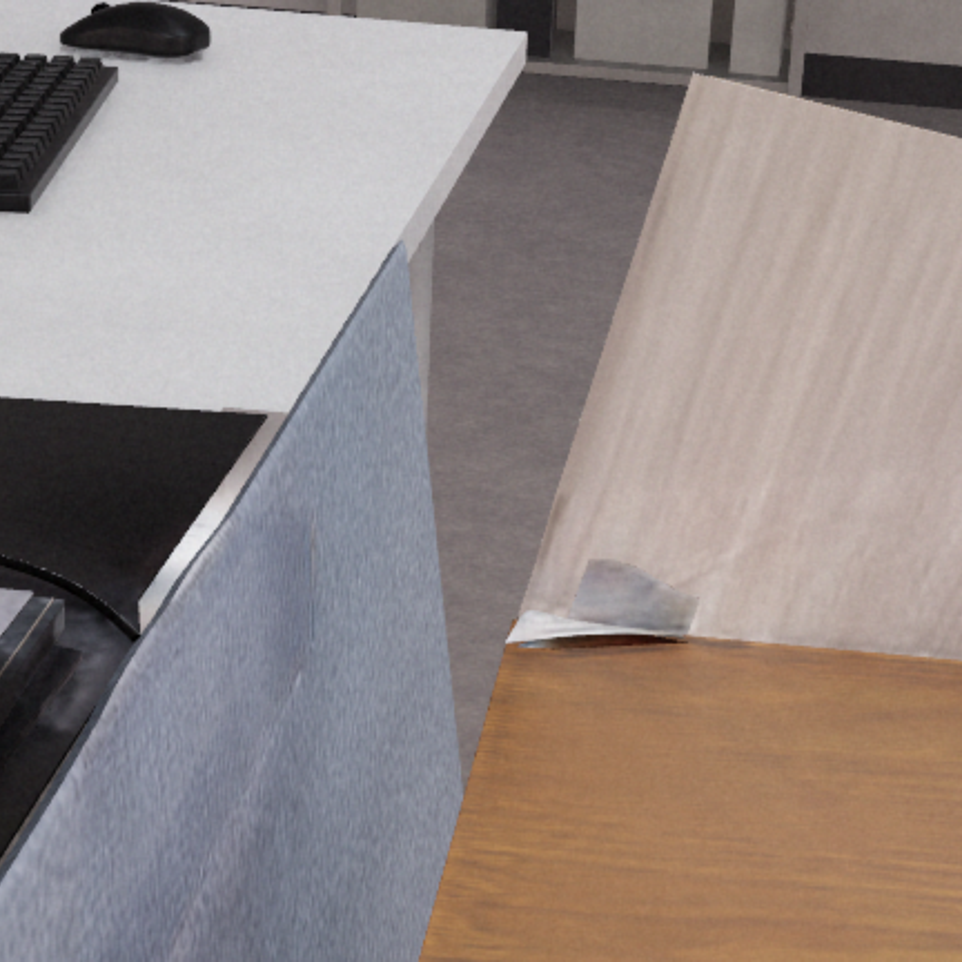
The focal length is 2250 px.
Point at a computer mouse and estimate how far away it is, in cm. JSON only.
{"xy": [139, 23], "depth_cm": 168.9}
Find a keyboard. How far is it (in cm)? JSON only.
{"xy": [25, 128], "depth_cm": 141.8}
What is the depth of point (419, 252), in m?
1.874
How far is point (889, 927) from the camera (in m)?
0.682
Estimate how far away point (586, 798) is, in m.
0.741
